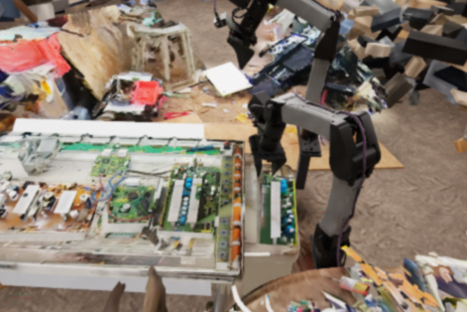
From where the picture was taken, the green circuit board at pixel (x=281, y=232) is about 113 cm away.
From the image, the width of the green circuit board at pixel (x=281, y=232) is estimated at 12 cm.
